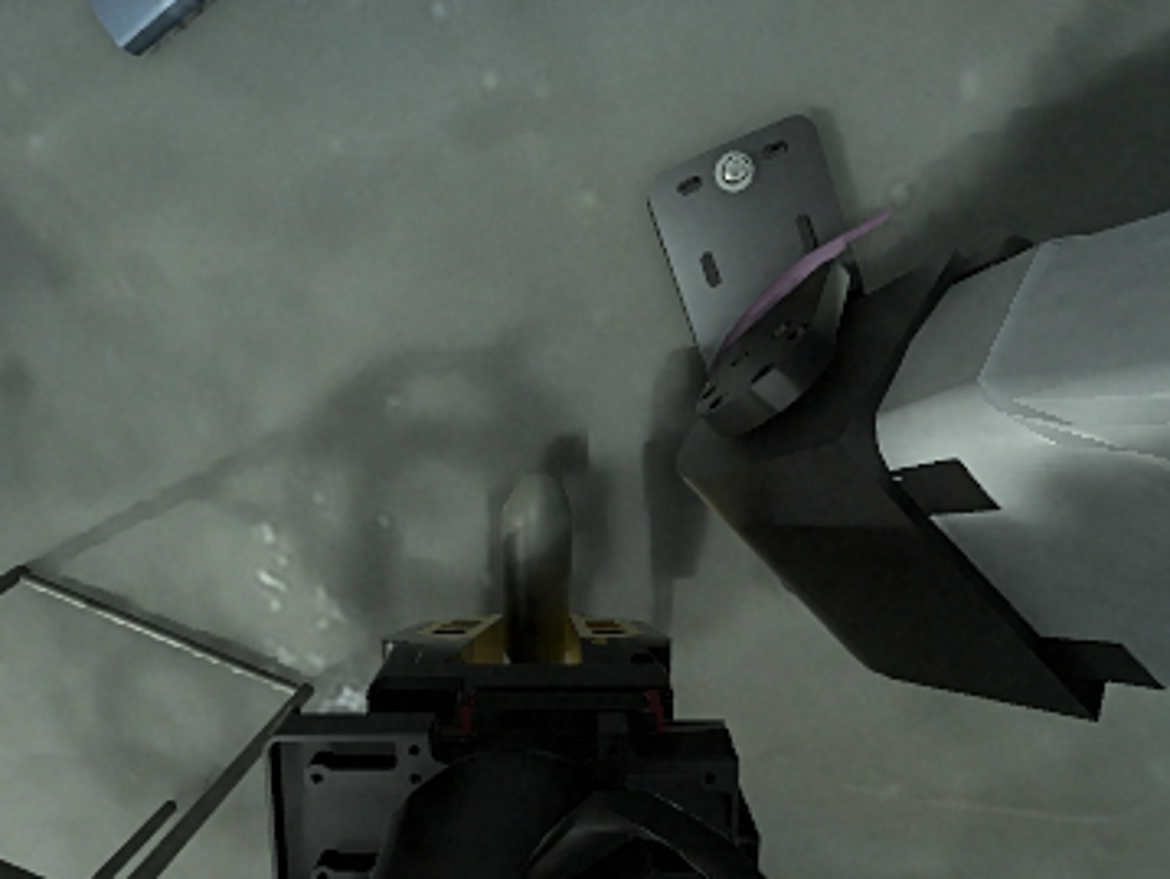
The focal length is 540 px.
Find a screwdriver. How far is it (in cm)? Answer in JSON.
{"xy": [531, 530], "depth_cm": 18.2}
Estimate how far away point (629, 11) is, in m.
0.22
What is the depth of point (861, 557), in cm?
10.2
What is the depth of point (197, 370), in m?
0.28
